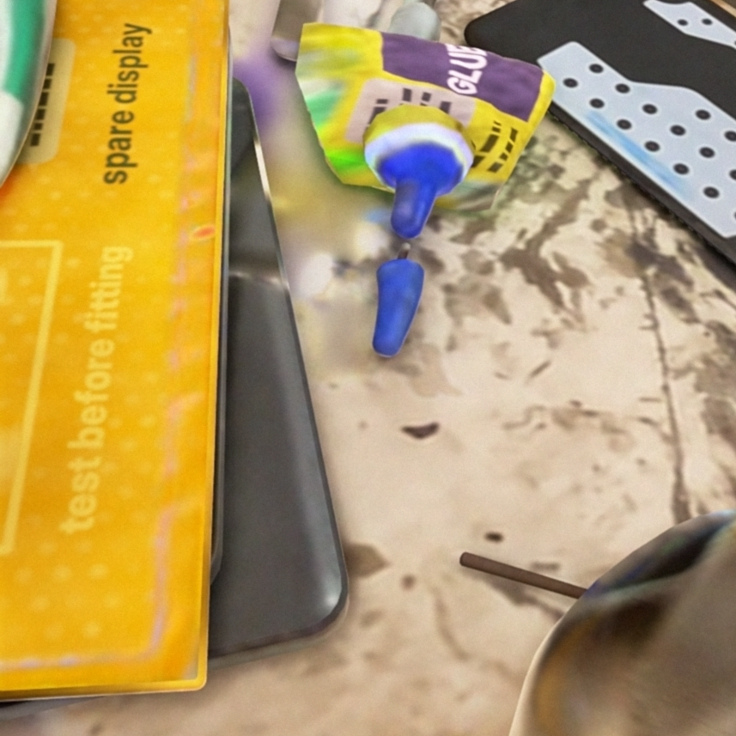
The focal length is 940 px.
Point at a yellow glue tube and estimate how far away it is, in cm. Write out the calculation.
Pixel: (452, 103)
Opposite edges: (311, 117), (517, 158)
Apparent size = sqrt((517 - 311)^2 + (158 - 117)^2) = 210 px
Real size ≈ 5.1 cm
Distance = focal length * real size / apparent size = 940 * 5.1 / 210 = 22.8 cm
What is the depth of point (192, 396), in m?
0.16
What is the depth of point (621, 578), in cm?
9.2
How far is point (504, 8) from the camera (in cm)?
26.7
